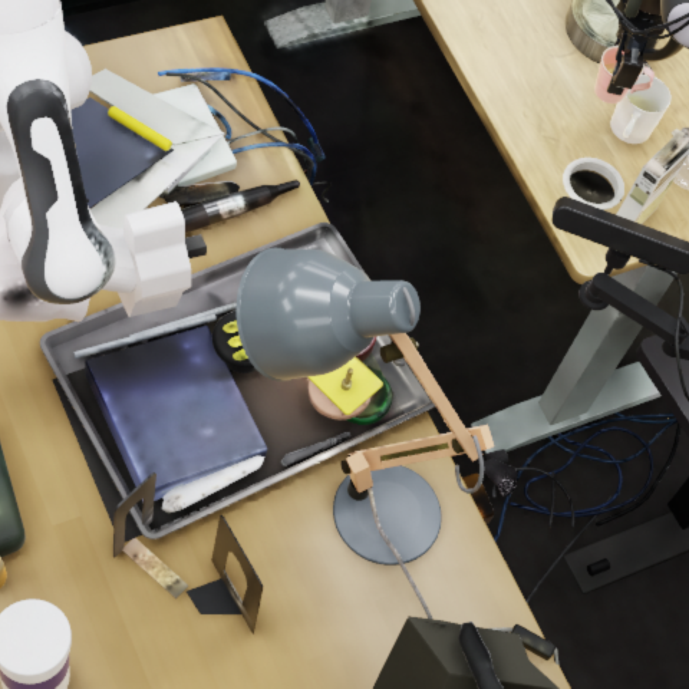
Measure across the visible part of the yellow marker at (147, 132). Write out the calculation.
Actual span ≈ 10.7 cm
Edges: (109, 109), (170, 147)
Span in the image = sqrt((170 - 109)^2 + (147 - 109)^2) = 72 px
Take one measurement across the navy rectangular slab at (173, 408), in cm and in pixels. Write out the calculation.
Actual span ≈ 18.0 cm
Edges: (112, 436), (233, 381)
Span in the image = sqrt((233 - 112)^2 + (436 - 381)^2) = 133 px
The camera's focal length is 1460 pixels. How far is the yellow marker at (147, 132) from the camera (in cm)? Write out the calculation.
Depth = focal length * actual span / span in the image = 1460 * 10.7 / 72 = 217.0 cm
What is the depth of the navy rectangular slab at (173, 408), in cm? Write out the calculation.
Depth = focal length * actual span / span in the image = 1460 * 18.0 / 133 = 197.6 cm
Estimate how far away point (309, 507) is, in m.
1.92
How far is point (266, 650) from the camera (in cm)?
181.8
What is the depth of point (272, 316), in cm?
152.6
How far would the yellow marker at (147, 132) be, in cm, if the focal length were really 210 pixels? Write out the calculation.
Depth = focal length * actual span / span in the image = 210 * 10.7 / 72 = 31.2 cm
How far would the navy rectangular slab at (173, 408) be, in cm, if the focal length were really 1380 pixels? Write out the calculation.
Depth = focal length * actual span / span in the image = 1380 * 18.0 / 133 = 186.8 cm
